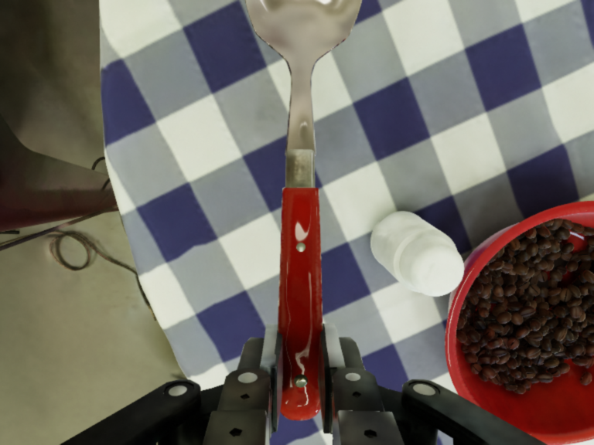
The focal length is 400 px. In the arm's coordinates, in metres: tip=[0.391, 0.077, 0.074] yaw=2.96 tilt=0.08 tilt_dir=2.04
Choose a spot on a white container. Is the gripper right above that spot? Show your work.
White container: at (426, 250)
Where the gripper would land: (289, 253)
Offset right in the image ≈ 0.073 m
Offset up in the image ≈ 0.019 m
Image right, in the arm's axes = (cos(yaw), sin(yaw)) = (cos(2.96), sin(2.96)) = (-0.984, 0.181)
Image up, in the arm's axes = (-sin(yaw), cos(yaw)) = (-0.181, -0.984)
Move = offset right × image right + offset up × image up = 0.073 × (-0.984, 0.181) + 0.019 × (-0.181, -0.984) = (-0.075, -0.005) m
Goal = tip + move = (0.391, 0.077) + (-0.075, -0.005) = (0.316, 0.072) m
Length of the move = √((-0.075)² + (-0.005)²) = 0.075 m
Lined up (within 0.02 m)? 0.075 ≥ 0.02, so no
